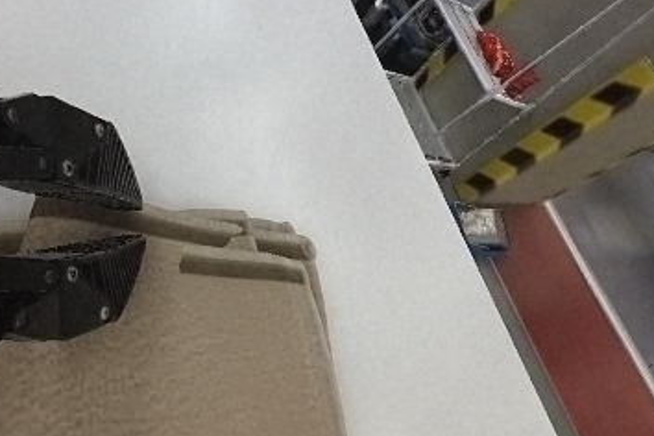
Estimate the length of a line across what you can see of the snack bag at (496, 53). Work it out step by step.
Physical size ≈ 19.5 cm
Opposite edges: (485, 31), (506, 73)
Size in the image = sqrt((506 - 485)^2 + (73 - 31)^2) = 47 px
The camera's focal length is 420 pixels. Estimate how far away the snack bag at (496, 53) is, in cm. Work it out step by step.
Depth = focal length * physical size / size in the image = 420 * 19.5 / 47 = 174.3 cm
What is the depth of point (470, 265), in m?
0.36
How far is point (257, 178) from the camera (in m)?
0.29
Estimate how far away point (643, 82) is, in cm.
141.3
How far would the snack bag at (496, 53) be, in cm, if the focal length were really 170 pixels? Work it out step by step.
Depth = focal length * physical size / size in the image = 170 * 19.5 / 47 = 70.5 cm
